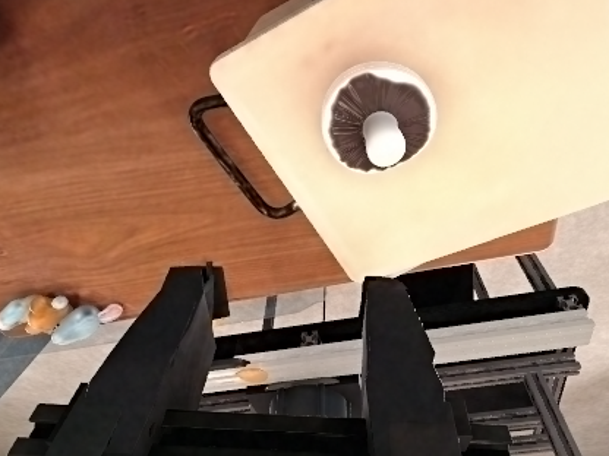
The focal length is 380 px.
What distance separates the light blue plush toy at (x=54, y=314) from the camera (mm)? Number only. 403
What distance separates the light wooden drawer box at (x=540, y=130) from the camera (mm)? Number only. 157
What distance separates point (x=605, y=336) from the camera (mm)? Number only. 1540
